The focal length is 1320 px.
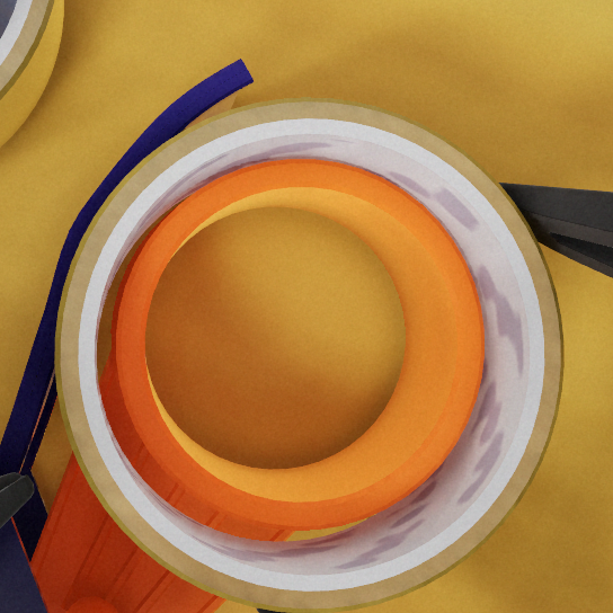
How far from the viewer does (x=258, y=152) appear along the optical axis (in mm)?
246

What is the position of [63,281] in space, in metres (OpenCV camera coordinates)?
(-0.045, -0.005, 0.244)

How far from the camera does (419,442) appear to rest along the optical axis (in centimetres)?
26.0

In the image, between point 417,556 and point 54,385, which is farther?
point 54,385

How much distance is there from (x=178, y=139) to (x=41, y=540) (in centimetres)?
11.2

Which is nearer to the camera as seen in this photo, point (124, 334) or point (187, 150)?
point (187, 150)

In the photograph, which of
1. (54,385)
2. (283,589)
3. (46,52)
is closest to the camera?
(283,589)

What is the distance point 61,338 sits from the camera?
0.223 meters

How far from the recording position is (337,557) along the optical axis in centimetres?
24.6

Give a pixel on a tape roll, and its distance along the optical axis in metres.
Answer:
(429,523), 0.242 metres

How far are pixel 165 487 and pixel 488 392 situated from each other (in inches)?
3.25

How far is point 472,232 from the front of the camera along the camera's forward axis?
0.808 ft

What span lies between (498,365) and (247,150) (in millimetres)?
64

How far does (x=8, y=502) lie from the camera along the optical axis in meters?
0.224

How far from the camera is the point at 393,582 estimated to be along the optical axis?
0.755ft

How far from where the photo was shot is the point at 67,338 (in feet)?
0.734

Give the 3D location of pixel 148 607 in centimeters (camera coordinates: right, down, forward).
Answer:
(-3.6, 6.8, 29.7)

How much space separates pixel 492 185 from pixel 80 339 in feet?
0.256
